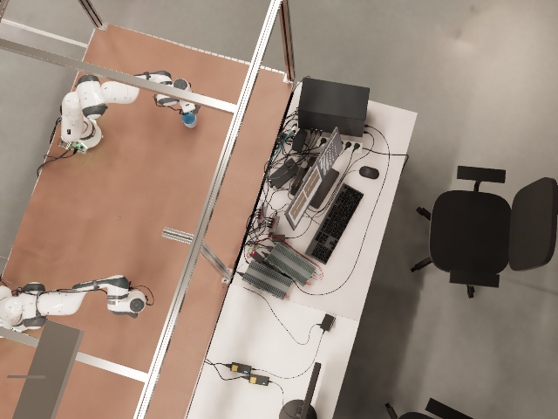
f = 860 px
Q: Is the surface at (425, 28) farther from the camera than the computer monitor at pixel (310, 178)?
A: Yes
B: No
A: A
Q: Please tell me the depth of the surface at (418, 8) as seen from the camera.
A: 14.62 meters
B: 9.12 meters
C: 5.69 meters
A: C
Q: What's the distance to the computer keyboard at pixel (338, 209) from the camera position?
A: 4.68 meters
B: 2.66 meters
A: A
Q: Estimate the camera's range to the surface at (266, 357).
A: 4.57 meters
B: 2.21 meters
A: A
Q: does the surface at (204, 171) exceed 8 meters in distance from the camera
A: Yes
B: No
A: B
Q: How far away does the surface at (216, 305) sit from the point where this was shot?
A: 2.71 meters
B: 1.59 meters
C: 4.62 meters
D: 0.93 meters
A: C
